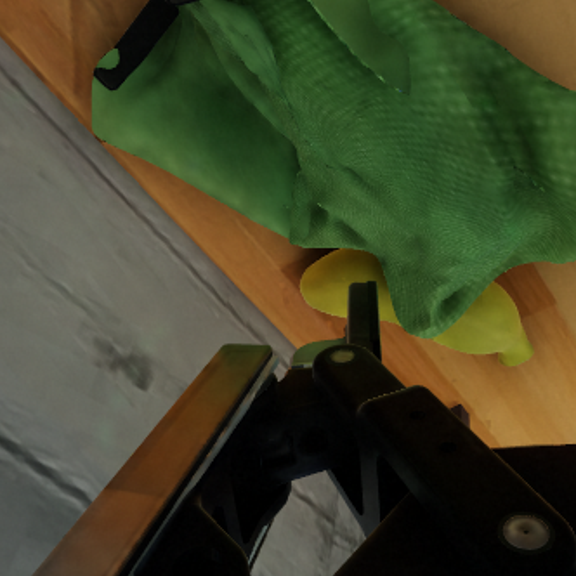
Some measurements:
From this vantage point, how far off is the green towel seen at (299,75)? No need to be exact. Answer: approximately 0.20 m
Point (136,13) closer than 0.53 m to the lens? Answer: yes
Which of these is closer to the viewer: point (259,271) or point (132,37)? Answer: point (132,37)
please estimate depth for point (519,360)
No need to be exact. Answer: approximately 0.26 m
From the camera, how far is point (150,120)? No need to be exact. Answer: approximately 0.23 m
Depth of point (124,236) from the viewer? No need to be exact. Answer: approximately 0.24 m
